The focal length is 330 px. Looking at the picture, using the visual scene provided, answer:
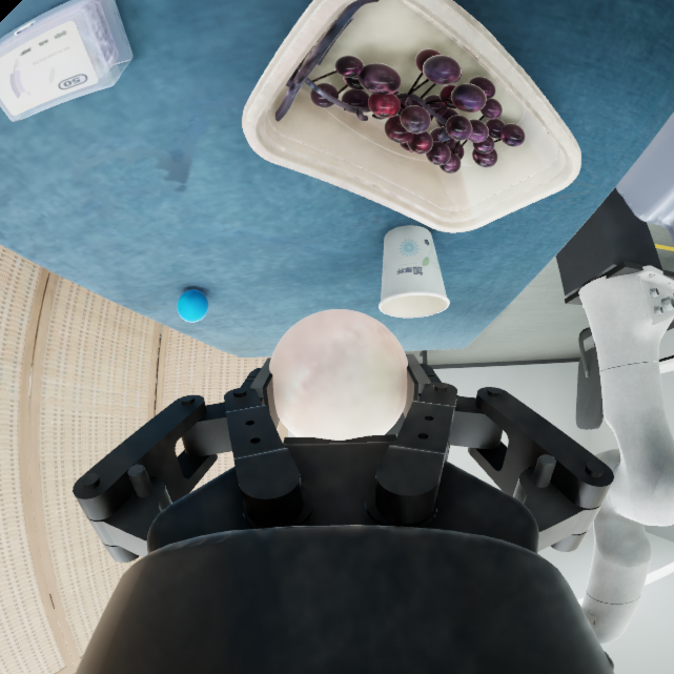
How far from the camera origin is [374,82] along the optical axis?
0.14 metres

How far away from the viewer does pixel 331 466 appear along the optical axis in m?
0.07

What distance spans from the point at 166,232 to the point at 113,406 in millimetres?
807

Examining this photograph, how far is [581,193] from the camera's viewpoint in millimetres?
240

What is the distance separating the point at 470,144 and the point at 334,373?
0.21 m

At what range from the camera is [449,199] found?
231 millimetres

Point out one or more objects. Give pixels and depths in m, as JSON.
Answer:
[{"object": "plastic box", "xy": [113, 63], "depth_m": 0.106}, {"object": "white paper cup", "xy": [410, 256], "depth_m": 0.315}, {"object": "blue ball", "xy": [196, 304], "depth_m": 0.460}, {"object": "light beige ball", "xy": [343, 381], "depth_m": 0.116}]

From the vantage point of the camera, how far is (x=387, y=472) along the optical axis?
59 mm

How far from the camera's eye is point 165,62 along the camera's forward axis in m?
0.14

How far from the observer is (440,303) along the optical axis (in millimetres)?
346

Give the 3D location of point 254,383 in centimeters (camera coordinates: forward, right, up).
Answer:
(12.4, -3.1, -1.7)

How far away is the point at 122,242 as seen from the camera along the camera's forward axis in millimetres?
328

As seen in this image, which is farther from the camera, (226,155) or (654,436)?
(654,436)

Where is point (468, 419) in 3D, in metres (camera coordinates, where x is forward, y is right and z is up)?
(0.104, 0.044, -0.027)

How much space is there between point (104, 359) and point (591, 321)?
3.936 ft

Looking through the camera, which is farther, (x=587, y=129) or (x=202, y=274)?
(x=202, y=274)

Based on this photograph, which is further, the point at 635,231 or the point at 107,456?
the point at 635,231

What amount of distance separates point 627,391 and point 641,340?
0.08 meters
